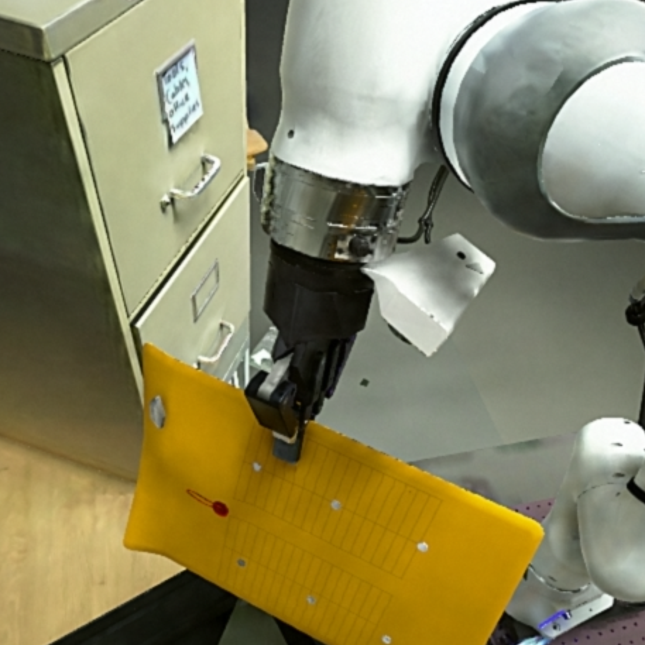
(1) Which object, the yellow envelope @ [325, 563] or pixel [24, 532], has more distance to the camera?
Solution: pixel [24, 532]
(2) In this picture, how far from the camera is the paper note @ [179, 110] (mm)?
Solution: 693
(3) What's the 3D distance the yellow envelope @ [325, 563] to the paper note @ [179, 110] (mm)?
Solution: 517
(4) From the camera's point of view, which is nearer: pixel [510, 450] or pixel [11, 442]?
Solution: pixel [11, 442]
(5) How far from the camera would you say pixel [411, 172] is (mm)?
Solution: 351
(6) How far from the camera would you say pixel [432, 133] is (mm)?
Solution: 339
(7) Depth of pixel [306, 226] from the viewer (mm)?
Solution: 343
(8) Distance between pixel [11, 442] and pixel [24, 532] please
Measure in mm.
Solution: 186
